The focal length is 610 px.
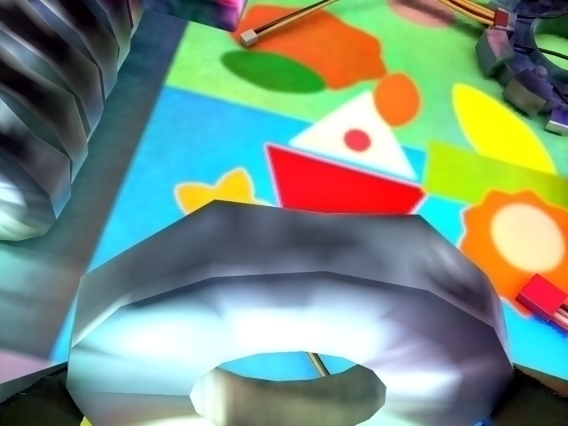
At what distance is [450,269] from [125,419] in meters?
0.051

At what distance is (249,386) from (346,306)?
39 mm

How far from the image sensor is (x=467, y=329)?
2.79 inches

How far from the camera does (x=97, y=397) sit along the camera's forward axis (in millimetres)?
83

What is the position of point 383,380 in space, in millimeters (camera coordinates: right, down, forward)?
(13, 22, 80)

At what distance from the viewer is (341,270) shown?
0.206 ft

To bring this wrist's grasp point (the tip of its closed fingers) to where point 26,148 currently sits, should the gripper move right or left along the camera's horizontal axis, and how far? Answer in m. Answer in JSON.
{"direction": "left", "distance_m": 0.053}

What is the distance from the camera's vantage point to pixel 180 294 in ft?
0.213

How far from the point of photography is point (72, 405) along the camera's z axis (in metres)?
0.083

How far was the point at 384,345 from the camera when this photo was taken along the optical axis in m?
0.073

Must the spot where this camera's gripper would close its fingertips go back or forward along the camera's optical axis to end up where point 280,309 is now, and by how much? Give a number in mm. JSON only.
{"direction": "back", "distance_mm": 25}

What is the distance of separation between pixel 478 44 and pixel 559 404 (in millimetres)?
174

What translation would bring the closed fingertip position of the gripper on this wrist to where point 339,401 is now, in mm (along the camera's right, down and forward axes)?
(8, 5, 4)

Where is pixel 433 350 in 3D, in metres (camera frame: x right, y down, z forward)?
(0.018, 0.017, 0.075)

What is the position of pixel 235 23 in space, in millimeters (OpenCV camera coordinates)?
(-13, -50, 160)

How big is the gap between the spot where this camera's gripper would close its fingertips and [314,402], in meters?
0.009

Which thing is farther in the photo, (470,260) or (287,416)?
(287,416)

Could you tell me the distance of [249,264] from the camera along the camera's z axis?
2.49 inches

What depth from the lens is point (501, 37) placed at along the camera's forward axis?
0.210 meters

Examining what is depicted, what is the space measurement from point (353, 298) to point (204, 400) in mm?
36

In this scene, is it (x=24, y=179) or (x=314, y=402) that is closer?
(x=314, y=402)

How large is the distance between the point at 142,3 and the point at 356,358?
12.2cm

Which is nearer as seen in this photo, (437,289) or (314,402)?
(437,289)

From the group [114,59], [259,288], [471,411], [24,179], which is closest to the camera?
[259,288]

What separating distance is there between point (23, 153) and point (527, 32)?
174mm

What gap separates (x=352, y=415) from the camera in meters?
0.092

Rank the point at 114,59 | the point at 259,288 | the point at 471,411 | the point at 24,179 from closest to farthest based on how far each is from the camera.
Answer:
the point at 259,288 → the point at 471,411 → the point at 24,179 → the point at 114,59
